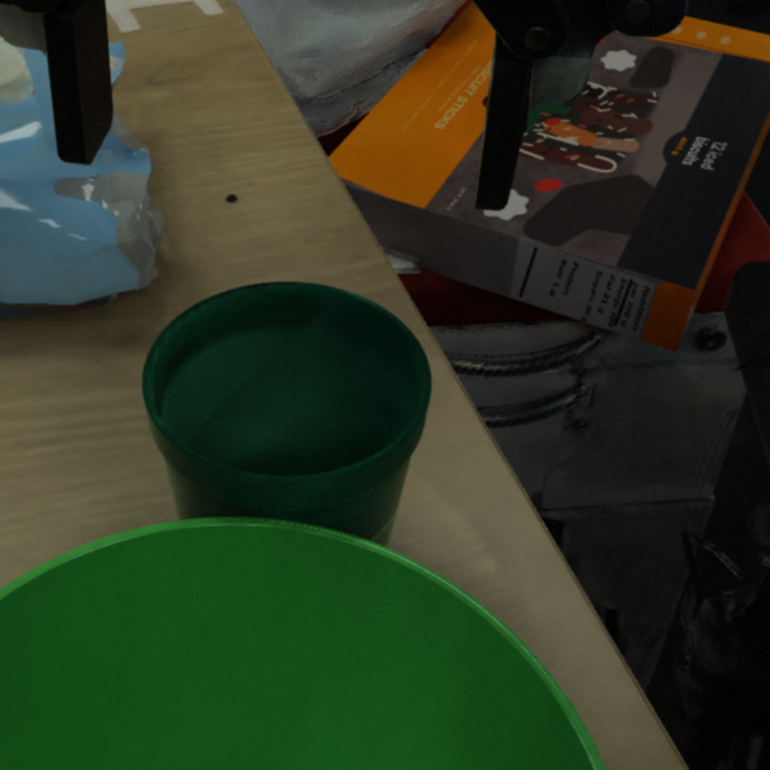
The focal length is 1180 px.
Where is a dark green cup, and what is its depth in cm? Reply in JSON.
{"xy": [288, 431], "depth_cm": 36.3}
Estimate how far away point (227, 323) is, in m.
0.337
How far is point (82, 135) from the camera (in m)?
0.259
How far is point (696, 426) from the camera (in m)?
0.879
